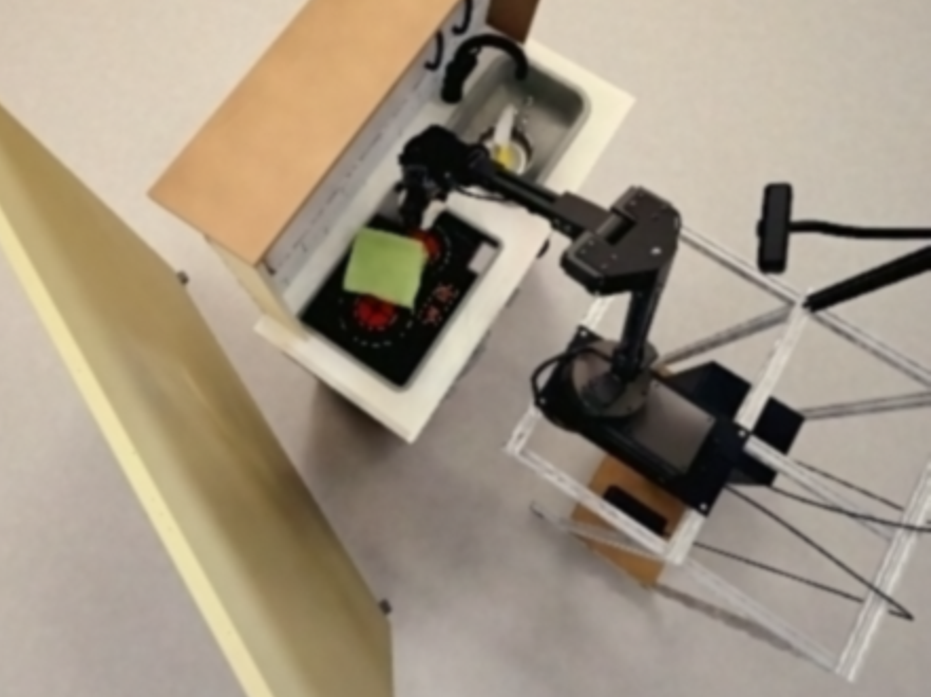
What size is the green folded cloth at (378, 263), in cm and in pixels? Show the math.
True size ≈ 10.6 cm
Edge pixels: (350, 256), (419, 275)
Size in pixels = √((419 − 350)² + (275 − 256)²) = 72 px
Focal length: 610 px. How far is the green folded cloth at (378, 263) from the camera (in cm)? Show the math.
Depth = focal length × true size / size in pixels = 610 × 10.6 / 72 = 89.8 cm
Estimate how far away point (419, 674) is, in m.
1.400
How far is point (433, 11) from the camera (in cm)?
52.1
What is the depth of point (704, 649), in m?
1.418
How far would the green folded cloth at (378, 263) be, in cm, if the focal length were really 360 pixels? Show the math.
Depth = focal length × true size / size in pixels = 360 × 10.6 / 72 = 53.0 cm
